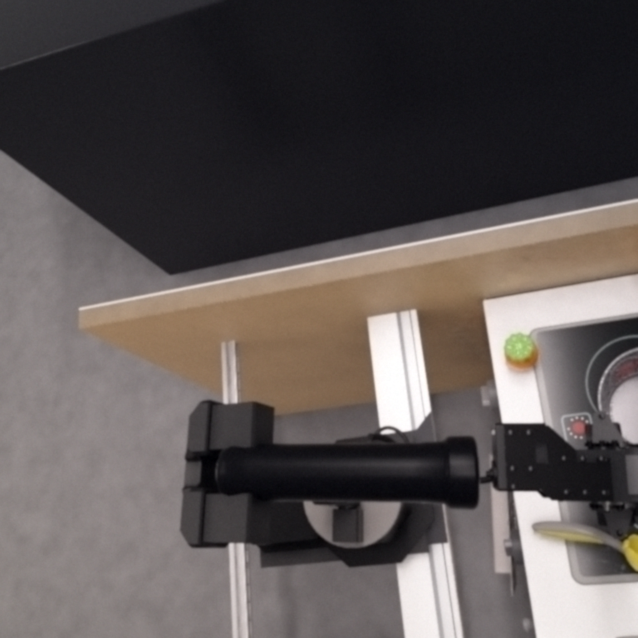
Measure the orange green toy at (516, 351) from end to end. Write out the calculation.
Physical span ≈ 3.9 cm
Endpoints: (504, 354), (537, 348)
Apparent span = √((537 − 504)² + (354 − 348)²) = 34 px
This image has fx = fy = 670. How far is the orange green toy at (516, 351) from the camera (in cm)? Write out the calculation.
Distance from the camera = focal length × physical span ÷ apparent span = 670 × 3.9 ÷ 34 = 76.9 cm
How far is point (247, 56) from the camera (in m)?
0.960
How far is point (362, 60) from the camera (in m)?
0.987
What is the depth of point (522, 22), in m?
0.944
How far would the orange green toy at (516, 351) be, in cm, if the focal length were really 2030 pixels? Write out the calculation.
Distance from the camera = focal length × physical span ÷ apparent span = 2030 × 3.9 ÷ 34 = 232.9 cm
